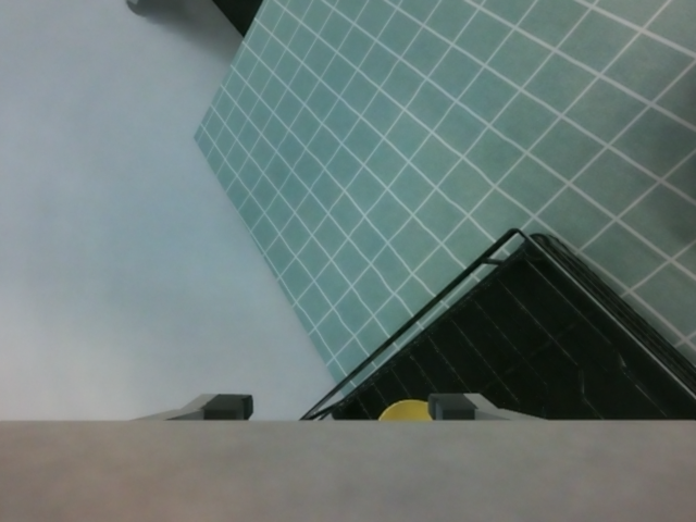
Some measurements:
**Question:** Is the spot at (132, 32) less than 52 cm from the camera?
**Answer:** no

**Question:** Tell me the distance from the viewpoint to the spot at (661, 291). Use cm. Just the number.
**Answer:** 29.0

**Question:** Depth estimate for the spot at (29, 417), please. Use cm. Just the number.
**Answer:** 26.5

